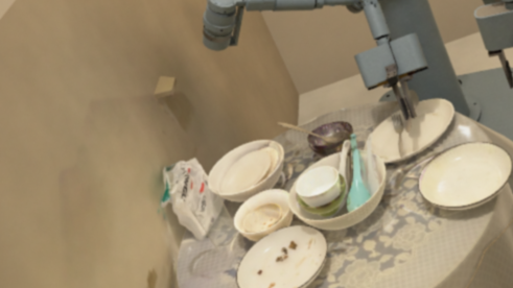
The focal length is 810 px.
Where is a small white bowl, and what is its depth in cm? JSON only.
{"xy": [321, 180], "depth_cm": 182.5}
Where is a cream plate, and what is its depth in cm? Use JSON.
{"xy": [461, 164], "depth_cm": 177.7}
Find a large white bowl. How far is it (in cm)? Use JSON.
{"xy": [264, 186], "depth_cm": 188.9}
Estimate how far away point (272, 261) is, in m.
1.729
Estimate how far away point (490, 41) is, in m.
1.615
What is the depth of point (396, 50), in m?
1.899
